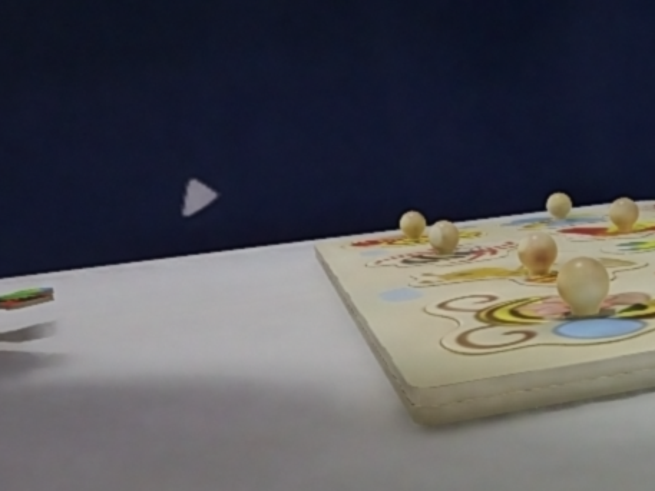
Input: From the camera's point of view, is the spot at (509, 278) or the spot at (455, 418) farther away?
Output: My answer is the spot at (509, 278).
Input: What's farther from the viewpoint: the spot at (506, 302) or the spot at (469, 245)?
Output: It's the spot at (469, 245).
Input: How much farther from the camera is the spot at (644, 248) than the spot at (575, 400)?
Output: 12.9 cm behind.
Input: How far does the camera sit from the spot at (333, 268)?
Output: About 33.2 cm.
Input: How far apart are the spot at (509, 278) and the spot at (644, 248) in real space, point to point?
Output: 5.8 cm
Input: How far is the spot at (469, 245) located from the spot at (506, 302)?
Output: ~13.6 cm
